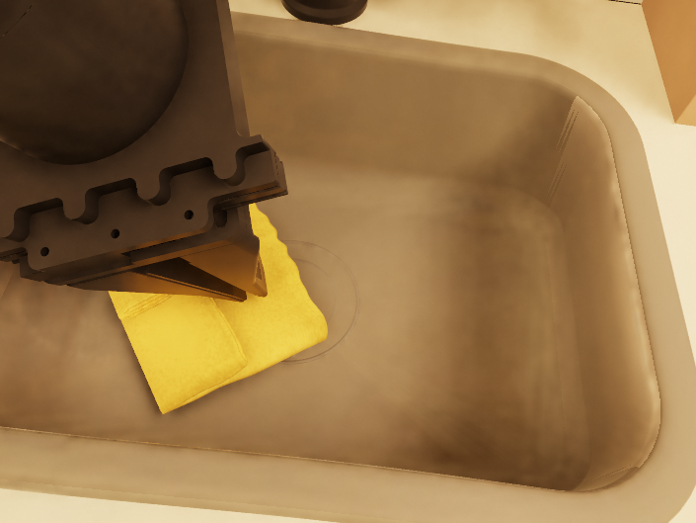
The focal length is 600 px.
(1) How much larger is the depth of the spot at (x=586, y=271) than that of the spot at (x=59, y=447)? Give it in m.
Solution: About 0.087 m.
(2) what's the real distance the spot at (x=451, y=242) to the spot at (x=8, y=69)
Give it in m.
Solution: About 0.197 m.
(3) In this picture, how far from the camera is the spot at (x=8, y=85)? Give it in m.
Solution: About 0.114 m.
(4) Does the spot at (x=174, y=102) appear closer to the camera than the spot at (x=451, y=242) in this picture? (yes/no)
Solution: Yes.
(5) The spot at (x=8, y=69) is how far from the camera? Give it in m.
Solution: About 0.111 m.
(6) Compute the depth of the spot at (x=346, y=67) in camera coordinates. Give it in m.
Solution: About 0.239 m.
(7) If you stretched a string from the spot at (x=346, y=67) straight to the spot at (x=174, y=102), how long would it be? Give it in m.
Solution: About 0.108 m.
